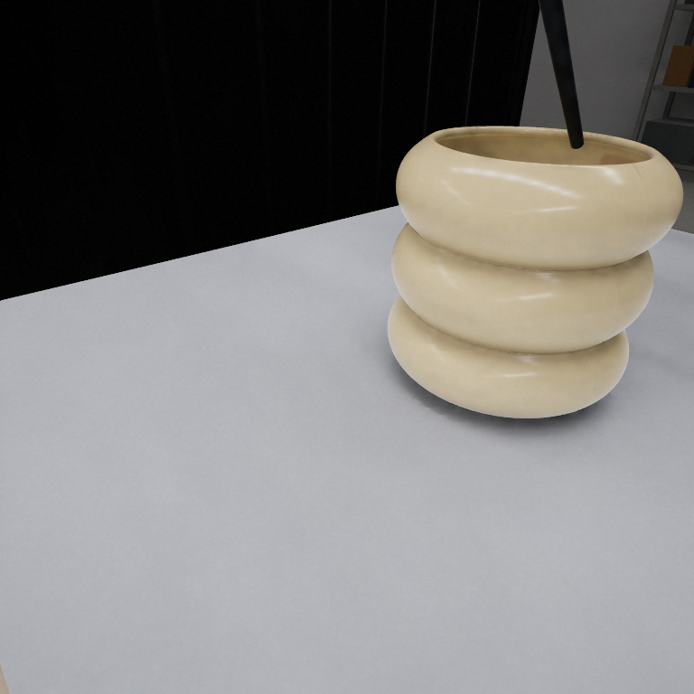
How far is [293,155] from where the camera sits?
56.50 inches

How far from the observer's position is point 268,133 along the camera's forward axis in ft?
4.437

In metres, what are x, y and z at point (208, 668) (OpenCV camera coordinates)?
(-0.034, 0.079, 0.132)

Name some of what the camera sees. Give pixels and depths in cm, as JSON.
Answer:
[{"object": "cream ribbed jar", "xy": [507, 301], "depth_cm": 18.4}]

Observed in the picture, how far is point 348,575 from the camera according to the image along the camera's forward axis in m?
0.155

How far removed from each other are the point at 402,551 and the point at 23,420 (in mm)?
155

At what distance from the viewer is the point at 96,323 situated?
0.281 meters

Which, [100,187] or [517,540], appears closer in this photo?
[517,540]

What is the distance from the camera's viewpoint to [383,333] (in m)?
0.279

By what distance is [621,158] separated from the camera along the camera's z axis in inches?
8.94

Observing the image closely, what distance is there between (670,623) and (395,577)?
0.075 meters

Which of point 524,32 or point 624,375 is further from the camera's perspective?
point 524,32

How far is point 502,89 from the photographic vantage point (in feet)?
4.526

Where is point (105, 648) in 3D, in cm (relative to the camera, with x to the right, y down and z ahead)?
(-6.1, 7.6, 13.5)

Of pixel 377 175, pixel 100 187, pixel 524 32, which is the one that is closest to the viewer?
pixel 100 187

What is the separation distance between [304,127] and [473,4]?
733 millimetres

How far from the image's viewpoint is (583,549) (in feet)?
0.541

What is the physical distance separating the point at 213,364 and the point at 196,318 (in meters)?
0.049
